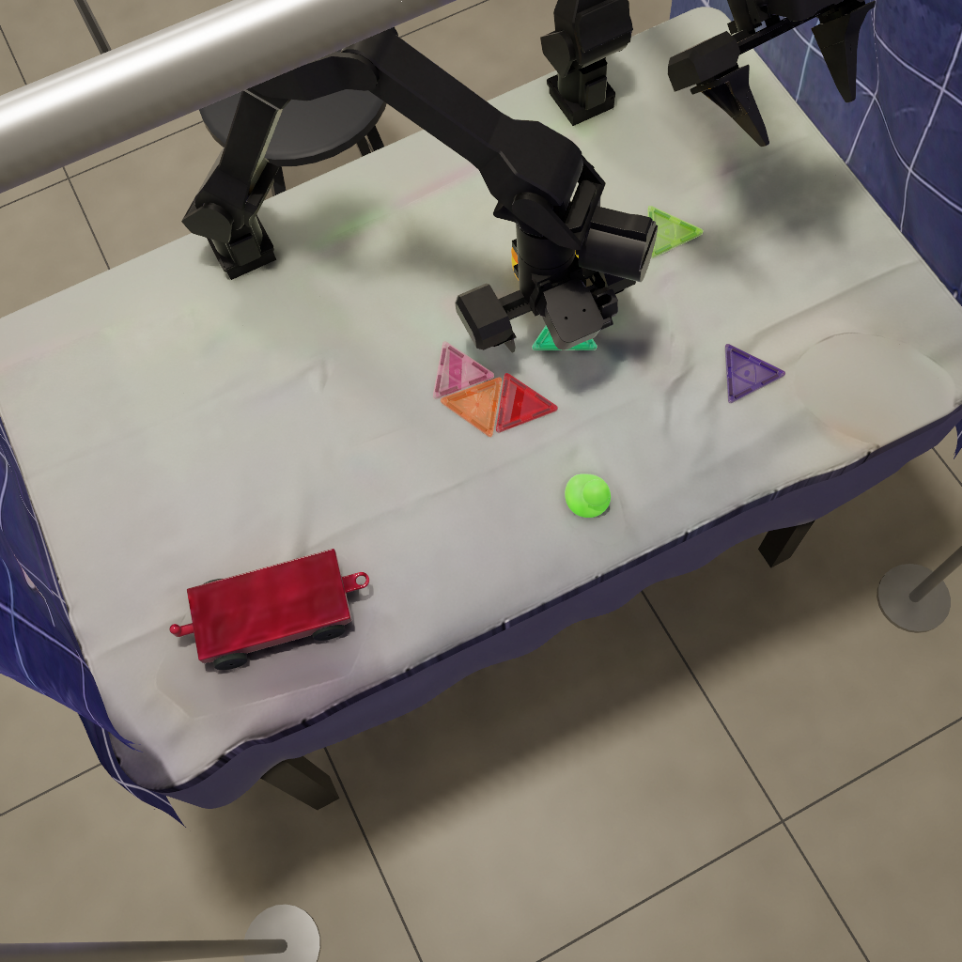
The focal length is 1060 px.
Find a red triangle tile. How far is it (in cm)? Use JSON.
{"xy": [518, 411], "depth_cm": 115.3}
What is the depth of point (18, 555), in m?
1.05
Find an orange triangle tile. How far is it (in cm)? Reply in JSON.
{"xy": [485, 395], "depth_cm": 116.3}
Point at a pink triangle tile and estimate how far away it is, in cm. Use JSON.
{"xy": [467, 370], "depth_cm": 117.6}
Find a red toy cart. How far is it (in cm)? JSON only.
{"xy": [322, 610], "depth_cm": 103.8}
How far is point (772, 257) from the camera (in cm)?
122.1
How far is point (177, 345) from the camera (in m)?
1.21
